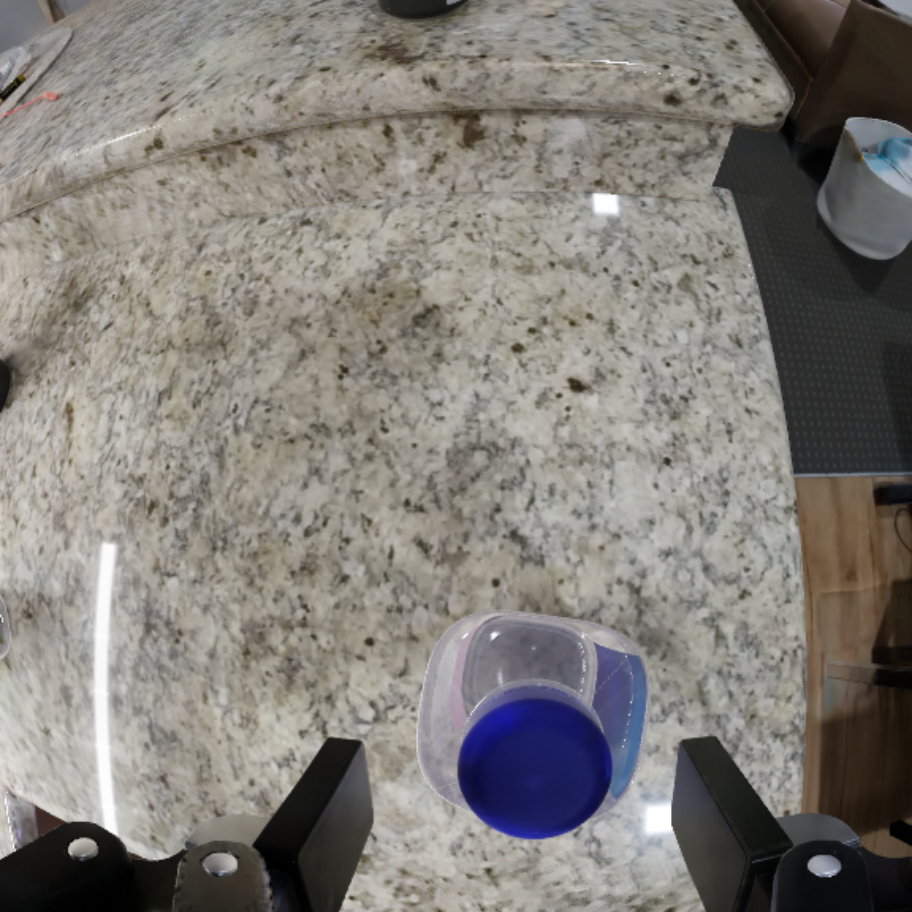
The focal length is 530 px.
Q: What's the distance to pixel x=575, y=409 from the camera position? Tell me briefly.
A: 11.7 inches or so.
Q: Tell me which way, left or right, the TCP should go for pixel x=243, y=326. Tell me briefly.
A: Looks like left.
Q: Under 30 inches from my fingertips to pixel x=573, y=84?
A: yep
